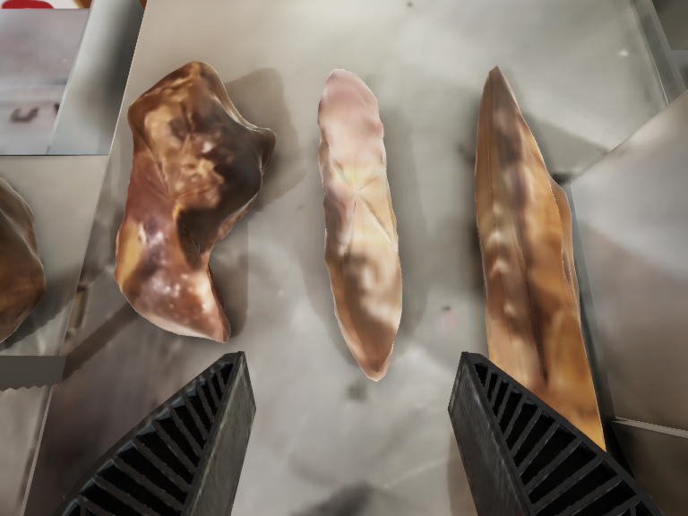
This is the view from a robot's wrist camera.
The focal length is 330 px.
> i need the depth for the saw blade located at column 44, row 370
173 mm
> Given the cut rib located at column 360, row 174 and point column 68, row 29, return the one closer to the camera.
the cut rib located at column 360, row 174
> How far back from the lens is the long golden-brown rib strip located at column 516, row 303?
169 mm
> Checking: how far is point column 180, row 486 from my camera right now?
63 mm
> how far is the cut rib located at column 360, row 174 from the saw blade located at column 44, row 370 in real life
199 mm
